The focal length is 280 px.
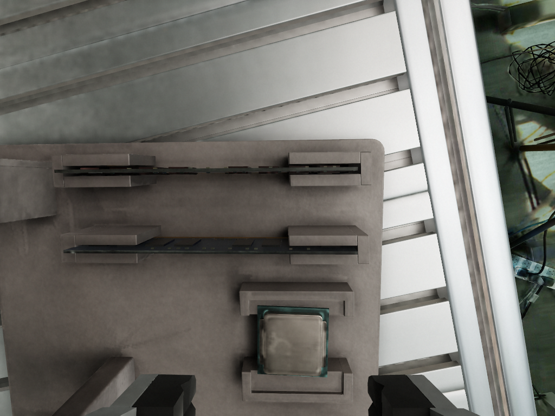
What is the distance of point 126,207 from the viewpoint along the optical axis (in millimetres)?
153

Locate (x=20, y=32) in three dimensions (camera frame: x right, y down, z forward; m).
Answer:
(-0.140, -0.096, 0.151)

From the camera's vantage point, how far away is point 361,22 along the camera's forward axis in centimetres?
14.4

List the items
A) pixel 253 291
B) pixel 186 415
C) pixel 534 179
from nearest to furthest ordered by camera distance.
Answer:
pixel 186 415 → pixel 253 291 → pixel 534 179

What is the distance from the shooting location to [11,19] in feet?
0.503

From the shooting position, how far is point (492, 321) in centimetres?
15.9

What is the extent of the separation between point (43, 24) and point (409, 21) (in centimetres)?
19.5

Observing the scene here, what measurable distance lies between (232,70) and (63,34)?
9.4 cm

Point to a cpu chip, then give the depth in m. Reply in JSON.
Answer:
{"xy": [302, 333], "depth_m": 0.140}

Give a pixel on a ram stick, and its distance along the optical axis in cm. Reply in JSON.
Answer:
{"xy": [262, 169], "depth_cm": 11.8}

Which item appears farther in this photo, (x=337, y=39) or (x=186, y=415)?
(x=337, y=39)

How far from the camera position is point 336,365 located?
15.1 cm

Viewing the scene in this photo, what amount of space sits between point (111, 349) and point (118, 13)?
18.8 cm

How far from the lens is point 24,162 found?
0.448ft

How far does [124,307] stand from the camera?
0.159 meters

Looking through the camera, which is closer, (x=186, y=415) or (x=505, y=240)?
(x=186, y=415)

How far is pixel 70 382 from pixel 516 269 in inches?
49.60

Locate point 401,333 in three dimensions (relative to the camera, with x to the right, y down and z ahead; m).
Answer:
(0.072, 0.073, 0.161)

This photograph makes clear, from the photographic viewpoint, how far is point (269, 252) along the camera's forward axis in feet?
0.401
